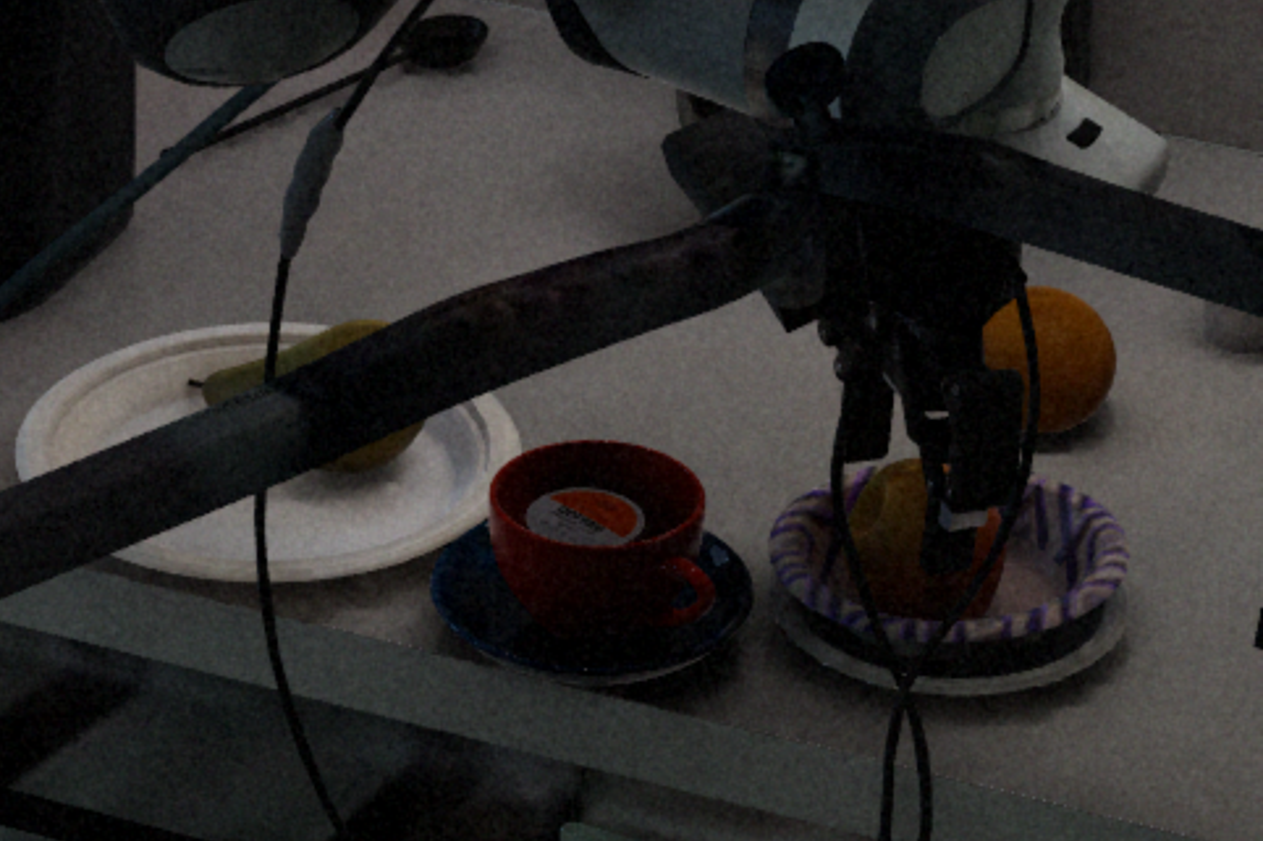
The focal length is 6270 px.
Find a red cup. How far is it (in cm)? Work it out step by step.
Location: (593, 596)
Edge pixels: (493, 552), (704, 530)
Span in the image = √((704 − 493)² + (552 − 530)²) = 212 px
Real span ≈ 8.9 cm
Distance from the camera = focal length × real span / span in the image = 6270 × 8.9 / 212 = 263.2 cm
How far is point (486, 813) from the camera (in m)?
2.71
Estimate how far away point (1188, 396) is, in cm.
283.6
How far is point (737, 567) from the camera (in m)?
2.68
